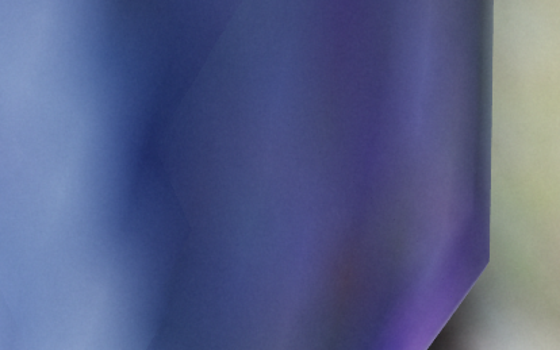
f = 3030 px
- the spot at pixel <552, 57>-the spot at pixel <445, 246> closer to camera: the spot at pixel <445, 246>
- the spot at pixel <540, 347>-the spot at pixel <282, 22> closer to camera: the spot at pixel <282, 22>
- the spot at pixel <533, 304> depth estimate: 413 millimeters
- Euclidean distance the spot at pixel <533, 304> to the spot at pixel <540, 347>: 7 millimeters
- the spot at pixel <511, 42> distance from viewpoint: 433 millimeters
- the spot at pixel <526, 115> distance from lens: 429 millimeters
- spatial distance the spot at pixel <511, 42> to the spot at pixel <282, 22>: 100 millimeters
